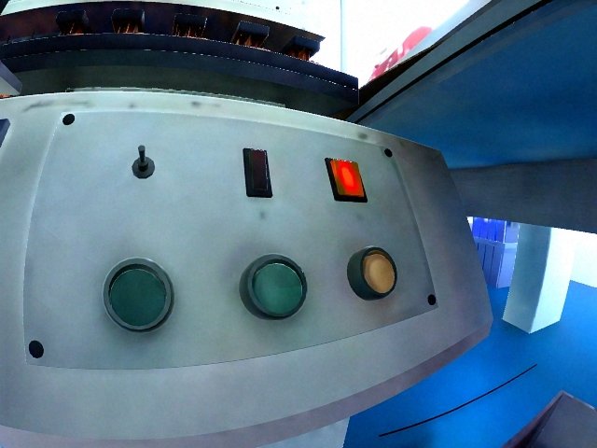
[request] Can you measure pixel [432, 99] to the green button near [139, 309] (centimetres)? Round it. Say it as you would aloud.
[reply] twenty-six centimetres
[request] Tell me the distance between the yellow button near [379, 269] and pixel [71, 203]. Answer in centimetres. Round it. Say it as you would aloud.
[reply] sixteen centimetres
[request] please estimate depth for the yellow button near [379, 269]
Answer in centimetres. Round it. Say it as you would aloud.
[reply] fourteen centimetres
